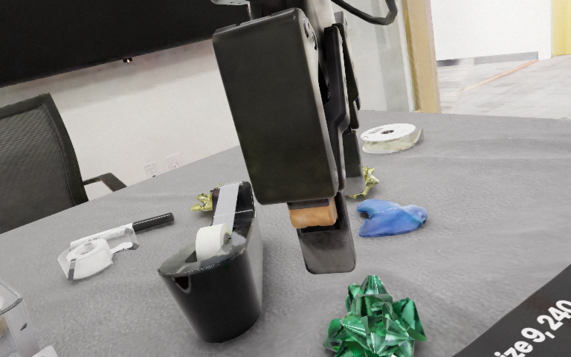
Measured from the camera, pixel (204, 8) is 177.4 cm away.
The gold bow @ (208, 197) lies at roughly 49.1 cm from the camera.
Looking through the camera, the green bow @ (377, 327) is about 21.9 cm away.
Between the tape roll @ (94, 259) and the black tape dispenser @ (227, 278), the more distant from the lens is the tape roll.
